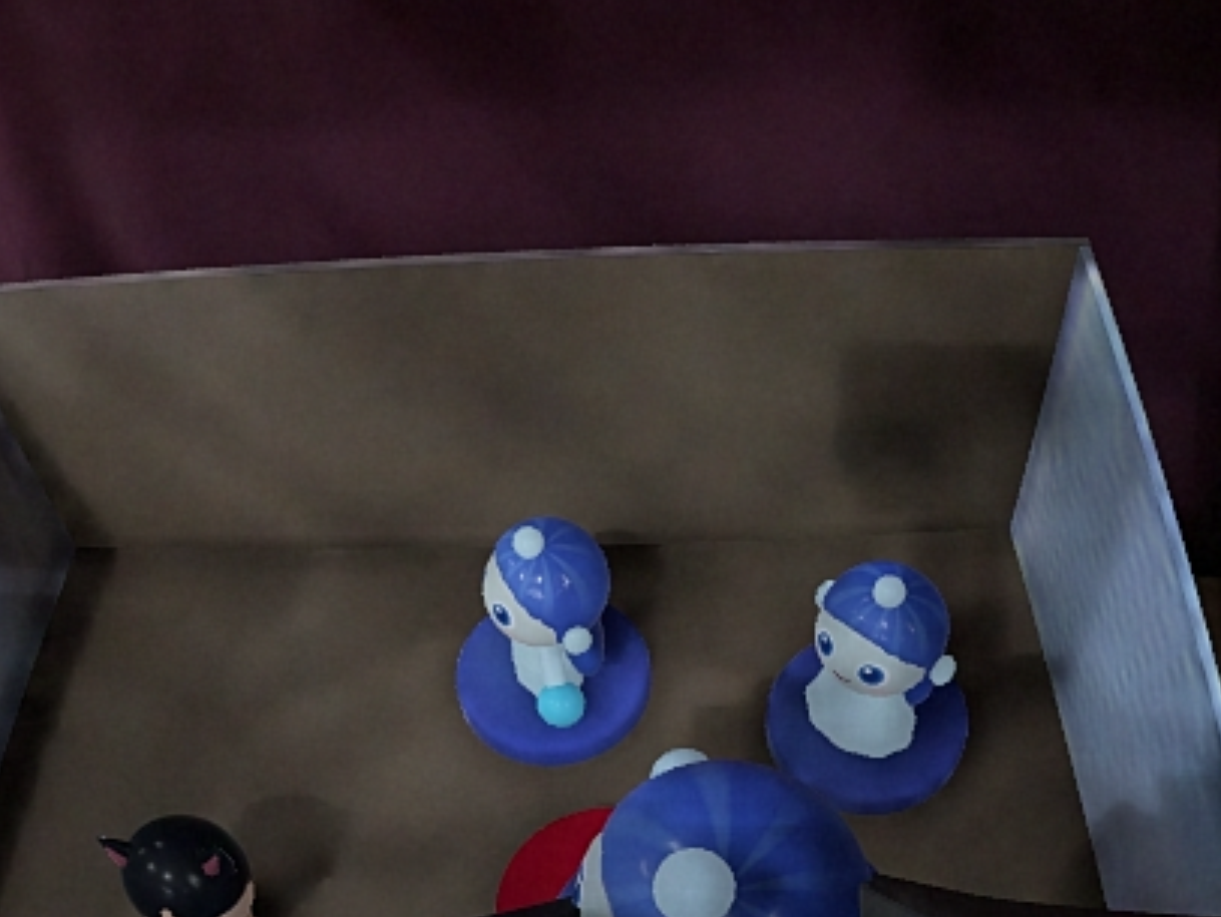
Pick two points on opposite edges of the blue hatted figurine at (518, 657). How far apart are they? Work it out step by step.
Real span ≈ 4.2 cm
Edges: (457, 686), (620, 610)
Span in pixels = √((620 − 457)² + (686 − 610)²) = 180 px
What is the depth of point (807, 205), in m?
0.271
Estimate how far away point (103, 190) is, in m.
0.311
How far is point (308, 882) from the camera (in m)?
0.218
